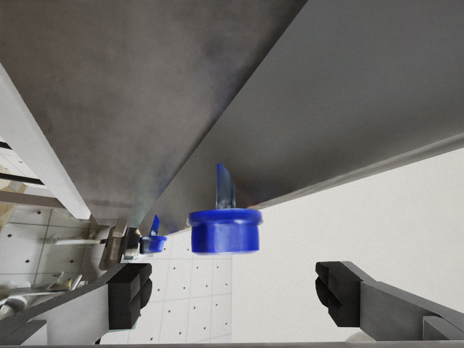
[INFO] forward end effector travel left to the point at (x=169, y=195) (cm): 14.3
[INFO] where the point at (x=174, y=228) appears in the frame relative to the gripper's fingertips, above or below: above
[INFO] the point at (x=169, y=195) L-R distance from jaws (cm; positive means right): -8.2
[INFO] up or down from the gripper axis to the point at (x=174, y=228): down
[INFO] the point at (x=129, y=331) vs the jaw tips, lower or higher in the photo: lower
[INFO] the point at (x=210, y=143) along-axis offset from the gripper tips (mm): 41
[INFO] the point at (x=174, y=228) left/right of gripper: left
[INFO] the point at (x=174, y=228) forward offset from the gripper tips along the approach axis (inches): 7.0
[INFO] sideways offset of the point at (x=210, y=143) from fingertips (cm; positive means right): -1.6
